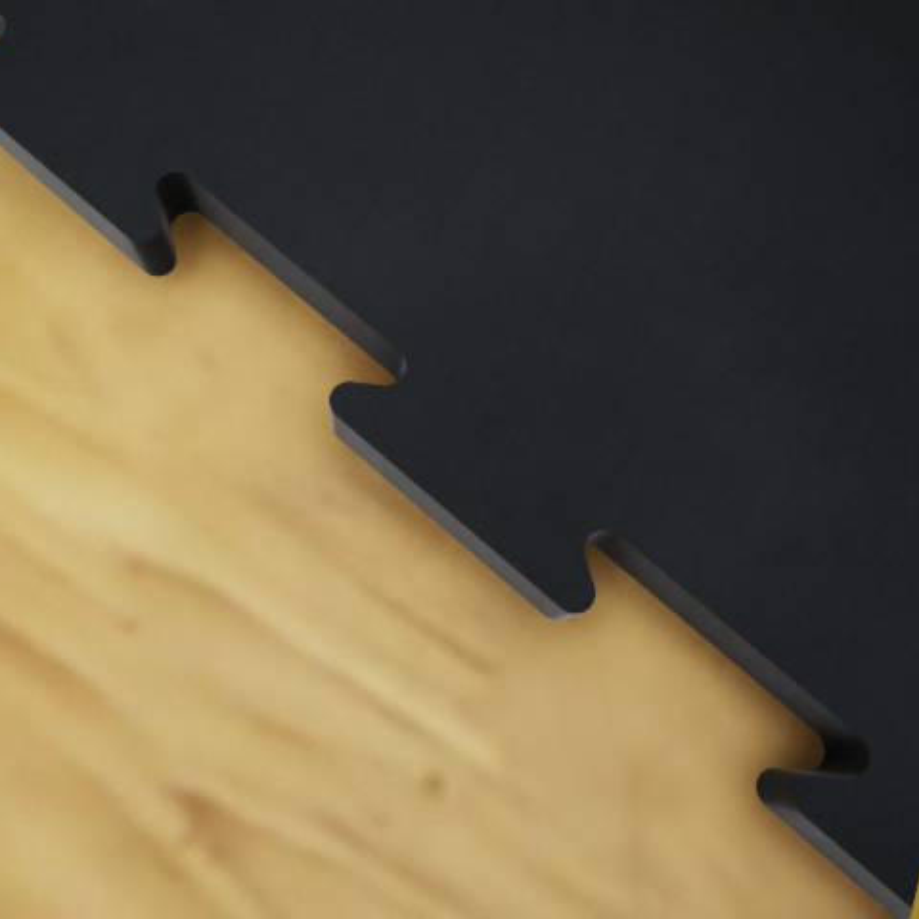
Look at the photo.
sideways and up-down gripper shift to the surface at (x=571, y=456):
Right by 30 mm / up by 5 mm.
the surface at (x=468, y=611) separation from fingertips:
111 mm.
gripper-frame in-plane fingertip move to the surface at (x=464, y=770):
Right by 8 mm / down by 58 mm.
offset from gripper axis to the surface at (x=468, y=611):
Right by 9 mm / down by 32 mm.
